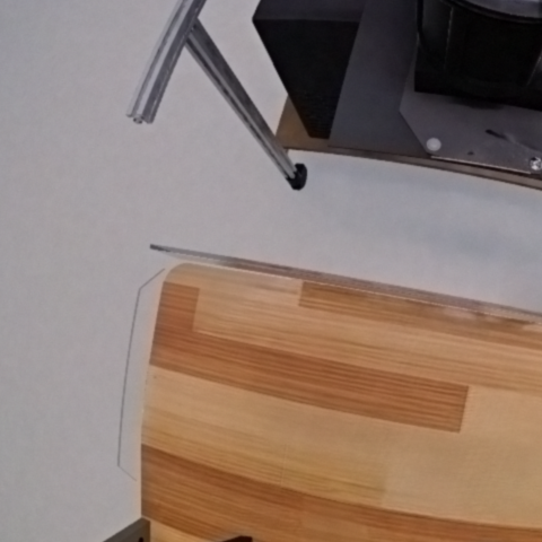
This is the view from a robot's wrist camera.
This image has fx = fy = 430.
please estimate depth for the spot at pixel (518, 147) 0.230 m.
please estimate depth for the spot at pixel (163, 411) 0.299 m.
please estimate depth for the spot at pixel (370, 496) 0.245 m.
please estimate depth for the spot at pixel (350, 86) 0.275 m.
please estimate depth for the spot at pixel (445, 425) 0.237 m.
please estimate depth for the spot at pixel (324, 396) 0.264 m.
